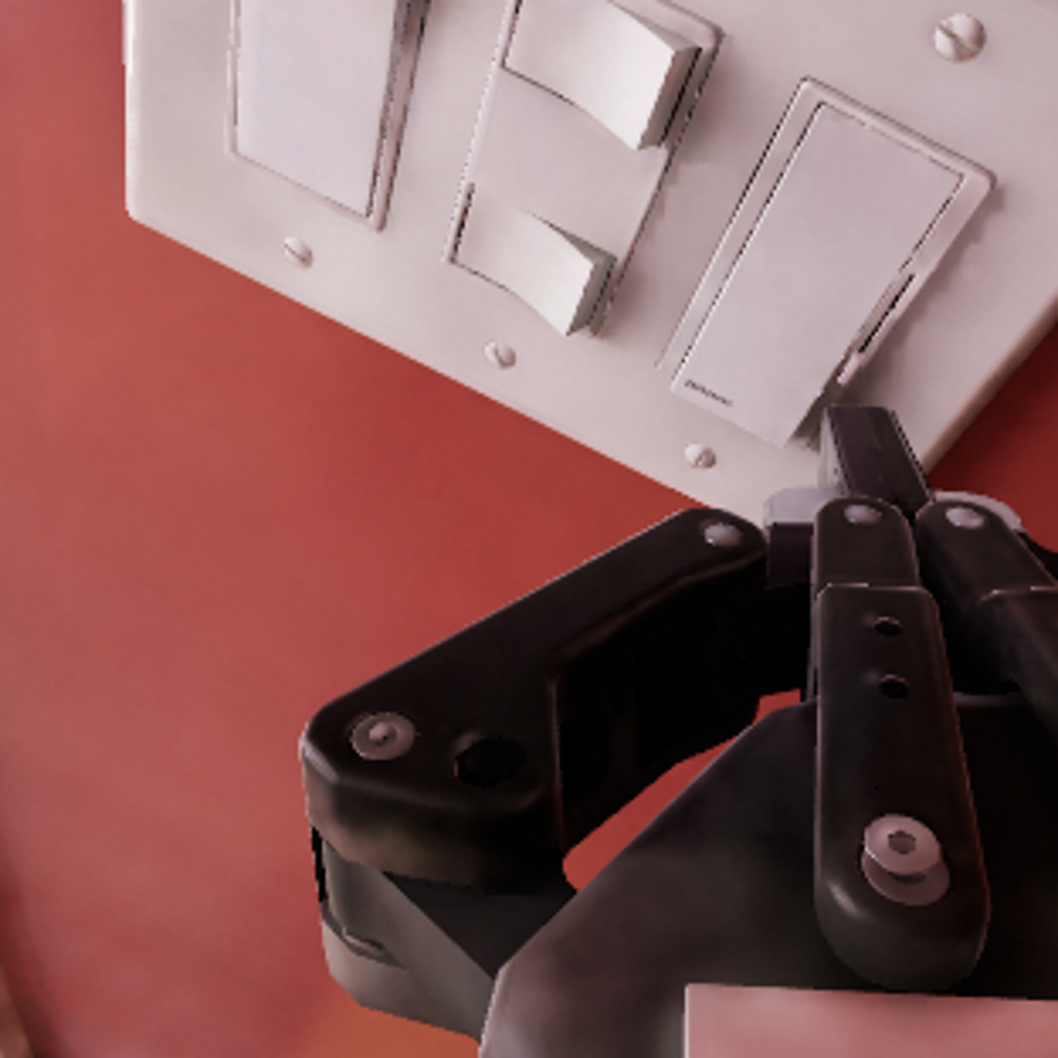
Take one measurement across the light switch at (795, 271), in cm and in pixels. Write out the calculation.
Real size: about 2.4 cm
Endpoints: (746, 245), (871, 311)
Apparent size = sqrt((871 - 746)^2 + (311 - 245)^2) = 141 px
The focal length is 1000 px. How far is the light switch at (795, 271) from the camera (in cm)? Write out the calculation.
Distance = focal length * real size / apparent size = 1000 * 2.4 / 141 = 17.0 cm
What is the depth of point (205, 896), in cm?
48.7
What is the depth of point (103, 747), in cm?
40.8
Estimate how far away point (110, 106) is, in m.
0.201
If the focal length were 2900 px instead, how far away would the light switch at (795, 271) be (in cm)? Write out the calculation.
Distance = focal length * real size / apparent size = 2900 * 2.4 / 141 = 49.4 cm
